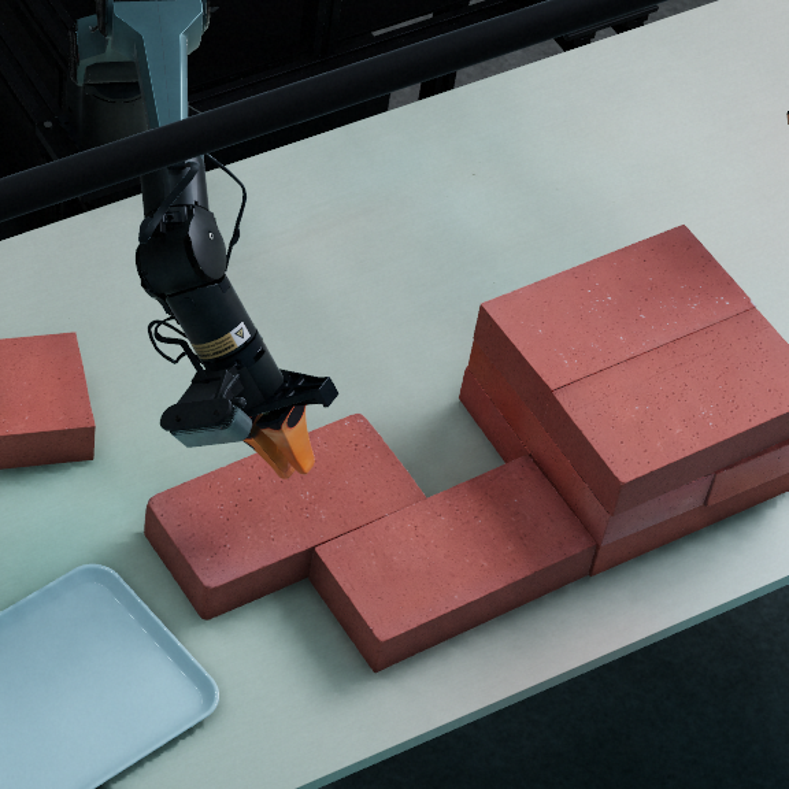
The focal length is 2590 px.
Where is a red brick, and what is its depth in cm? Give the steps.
Location: (695, 423)
Endpoints: (650, 350), (705, 475)
Span in the image = √((705 − 650)² + (475 − 350)²) = 137 px
Actual span ≈ 12.8 cm
Distance = focal length × actual span / span in the image = 2590 × 12.8 / 137 = 242.0 cm
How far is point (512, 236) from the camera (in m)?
2.701
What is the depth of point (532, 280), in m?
2.664
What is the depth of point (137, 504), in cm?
244.2
